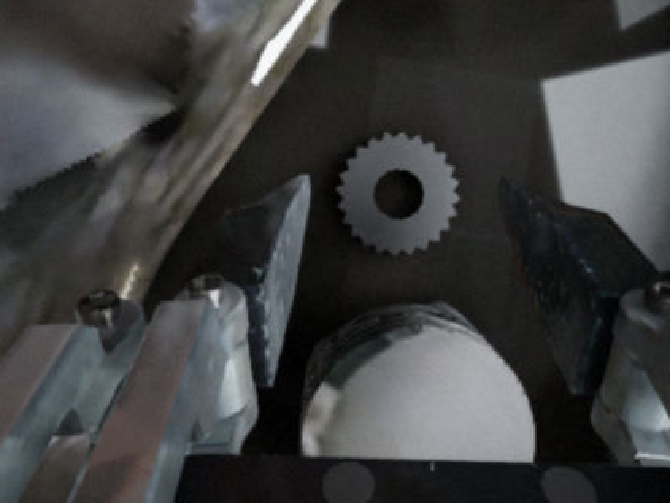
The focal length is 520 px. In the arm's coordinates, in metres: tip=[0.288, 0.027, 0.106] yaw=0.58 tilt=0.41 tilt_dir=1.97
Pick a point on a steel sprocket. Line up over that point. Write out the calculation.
Steel sprocket: pixel (431, 170)
Going straight down, the gripper lands at: (388, 184)
Gap right in the image ≈ 0.013 m
Gap up in the image ≈ 0.005 m
Image right, in the arm's axes = (cos(yaw), sin(yaw)) = (cos(0.58), sin(0.58)) = (0.836, 0.548)
Image up, in the arm's axes = (-sin(yaw), cos(yaw)) = (-0.548, 0.836)
Move = gap right × image right + gap up × image up = 0.013 × (0.836, 0.548) + 0.005 × (-0.548, 0.836) = (0.008, 0.011) m
New position = tip + move = (0.288, 0.027) + (0.008, 0.011) = (0.296, 0.038) m
Distance to move = √(0.008² + 0.011²) = 0.014 m
Already lined up (within 0.02 m)? 0.014 < 0.02, so yes
